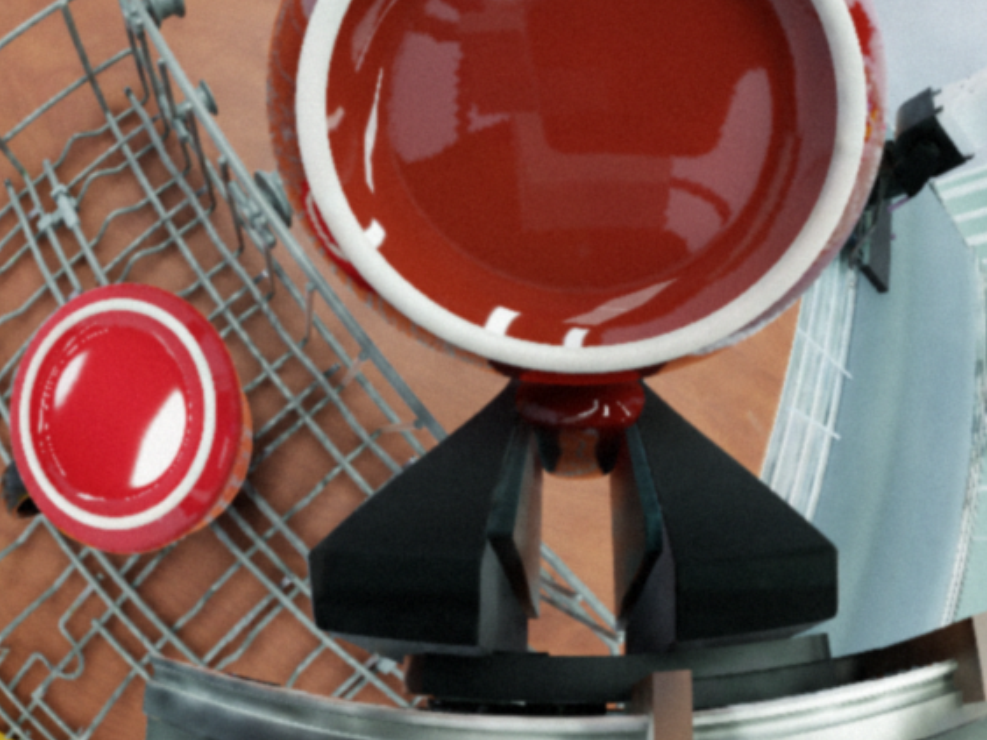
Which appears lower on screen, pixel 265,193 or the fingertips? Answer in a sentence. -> The fingertips are lower in the picture.
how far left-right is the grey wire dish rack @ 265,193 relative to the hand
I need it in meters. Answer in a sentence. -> The side offset from the fingertips to the grey wire dish rack @ 265,193 works out to 0.105 meters left.
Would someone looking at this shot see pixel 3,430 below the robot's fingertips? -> Yes.
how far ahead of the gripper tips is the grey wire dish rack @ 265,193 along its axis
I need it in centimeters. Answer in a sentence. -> In the gripper's forward direction, the gap from the tips to the grey wire dish rack @ 265,193 measures 5.3 centimeters.
